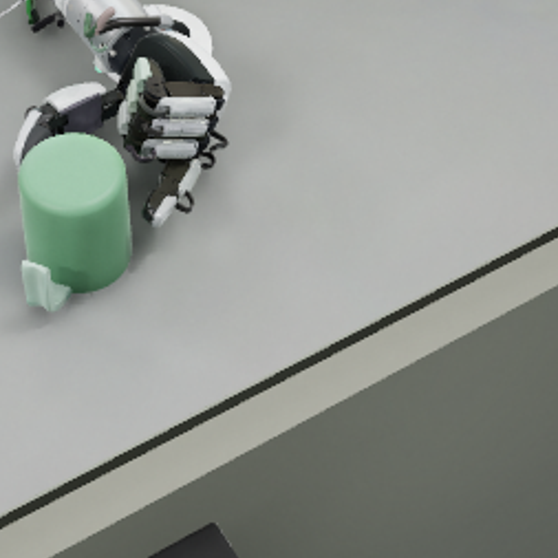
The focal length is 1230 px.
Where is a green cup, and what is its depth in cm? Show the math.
Location: (95, 243)
Edges: (71, 132), (78, 293)
Size in pixels = √((78 − 71)² + (293 − 132)²) = 161 px
True size ≈ 12.8 cm
Depth = focal length × true size ÷ size in pixels = 1230 × 12.8 ÷ 161 = 97.8 cm
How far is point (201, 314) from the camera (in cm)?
96.8
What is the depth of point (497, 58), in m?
1.118
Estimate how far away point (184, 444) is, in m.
0.351
